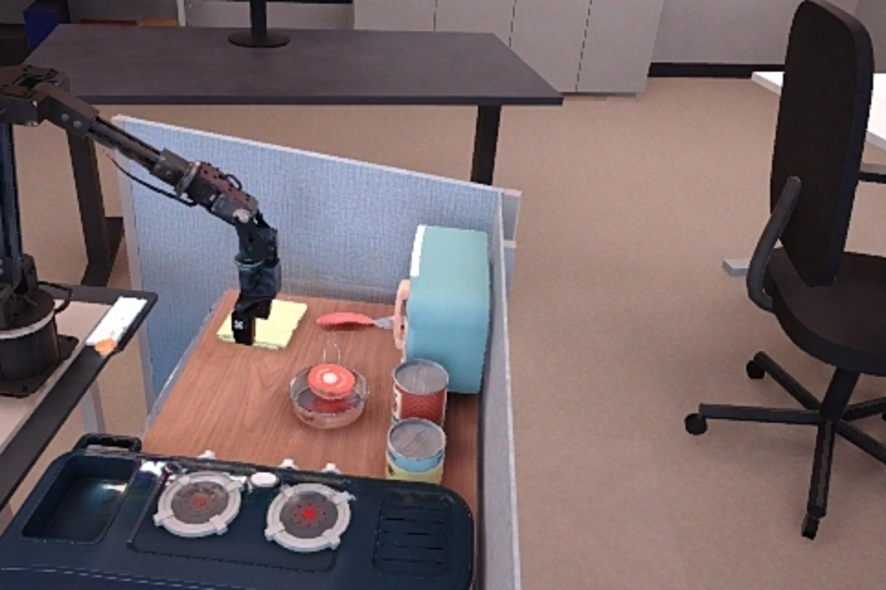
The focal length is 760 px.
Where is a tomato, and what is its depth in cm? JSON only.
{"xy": [337, 383], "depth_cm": 96.2}
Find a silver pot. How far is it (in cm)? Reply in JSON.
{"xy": [315, 405], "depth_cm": 96.4}
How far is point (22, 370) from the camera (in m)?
0.937
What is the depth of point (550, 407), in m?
2.086
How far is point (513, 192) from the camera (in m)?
1.115
